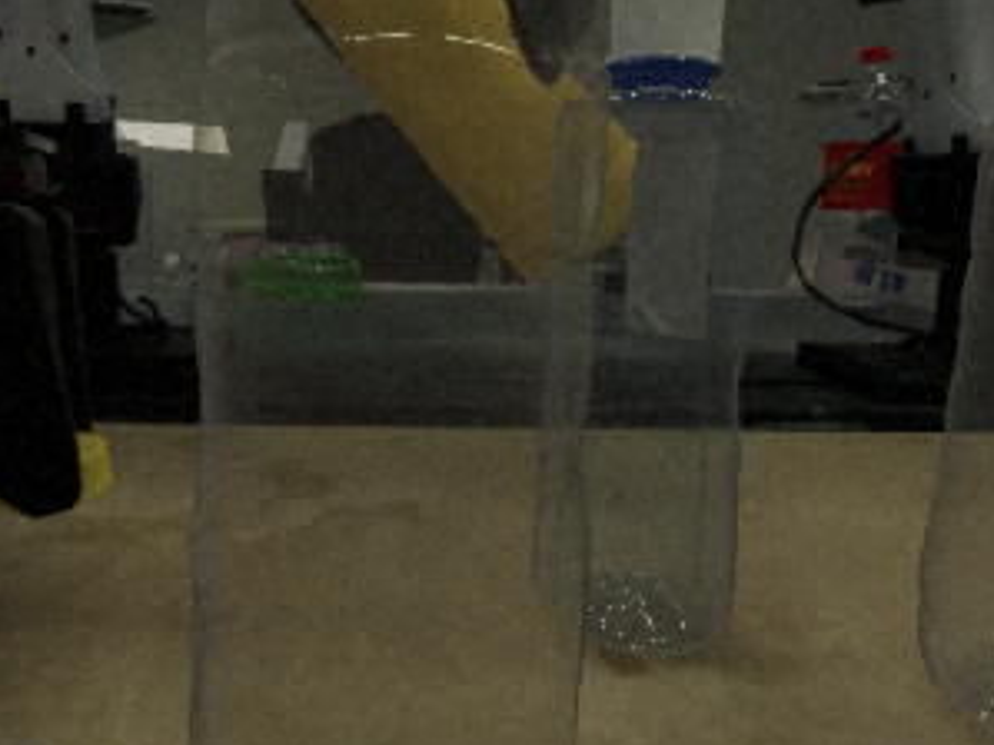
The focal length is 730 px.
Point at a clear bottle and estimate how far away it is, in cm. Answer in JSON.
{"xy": [367, 530], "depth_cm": 8.6}
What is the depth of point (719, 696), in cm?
19.0
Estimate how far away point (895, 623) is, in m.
0.225
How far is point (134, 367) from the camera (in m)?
0.445
